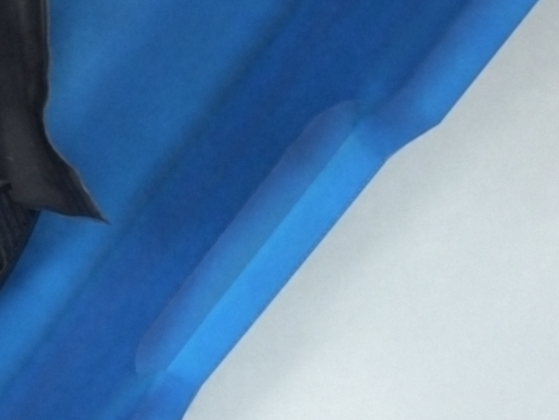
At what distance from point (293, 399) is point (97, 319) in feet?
0.270

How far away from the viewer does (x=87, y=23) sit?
0.644 ft

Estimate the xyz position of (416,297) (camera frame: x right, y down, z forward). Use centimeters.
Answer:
(4.6, 2.9, 23.5)

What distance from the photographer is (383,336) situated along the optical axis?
23.8 centimetres

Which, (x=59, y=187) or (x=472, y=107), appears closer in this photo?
(x=59, y=187)

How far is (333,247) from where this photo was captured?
0.743 feet

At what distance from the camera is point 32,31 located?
0.142 m

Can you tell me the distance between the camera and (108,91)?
0.665ft

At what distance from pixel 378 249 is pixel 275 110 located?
0.076 m

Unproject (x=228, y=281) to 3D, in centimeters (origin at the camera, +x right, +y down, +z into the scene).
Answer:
(-1.1, 1.5, 15.2)

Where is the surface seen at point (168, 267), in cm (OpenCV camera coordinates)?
(-2.8, 1.4, 17.5)

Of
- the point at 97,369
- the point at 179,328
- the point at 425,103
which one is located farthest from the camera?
the point at 97,369

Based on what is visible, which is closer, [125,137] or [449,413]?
[125,137]

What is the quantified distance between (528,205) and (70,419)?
0.155 meters

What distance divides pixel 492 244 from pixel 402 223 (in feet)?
0.106

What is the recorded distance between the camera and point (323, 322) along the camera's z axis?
235mm

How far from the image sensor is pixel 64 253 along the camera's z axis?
0.216 m

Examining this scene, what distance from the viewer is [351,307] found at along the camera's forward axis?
23.4cm

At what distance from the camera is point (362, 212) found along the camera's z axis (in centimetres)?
22.4

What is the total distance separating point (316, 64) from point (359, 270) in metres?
0.086

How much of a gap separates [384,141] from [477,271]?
0.108 m

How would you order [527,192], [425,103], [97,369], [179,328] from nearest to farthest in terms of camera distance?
1. [425,103]
2. [179,328]
3. [97,369]
4. [527,192]
